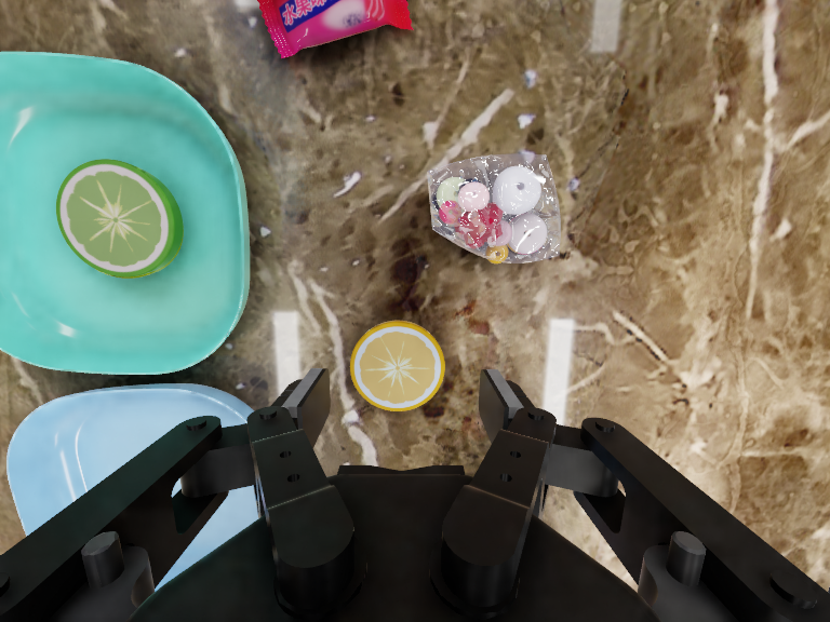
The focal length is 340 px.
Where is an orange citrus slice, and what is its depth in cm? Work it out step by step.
Location: (395, 360)
Edges: (350, 366), (444, 366)
Size in the image = 444 − 350 = 94 px
Physical size ≈ 5.0 cm
Distance from the camera = focal length × physical size ÷ size in the image = 340 × 5.0 ÷ 94 = 18.1 cm
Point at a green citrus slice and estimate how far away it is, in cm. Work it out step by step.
Location: (126, 207)
Edges: (94, 268), (143, 169)
Size in the image = √((143 − 94)² + (268 − 169)²) = 110 px
Physical size ≈ 5.0 cm
Distance from the camera = focal length × physical size ÷ size in the image = 340 × 5.0 ÷ 110 = 15.5 cm
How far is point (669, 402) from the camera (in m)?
0.196
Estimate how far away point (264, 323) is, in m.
0.181
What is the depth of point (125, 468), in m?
0.080
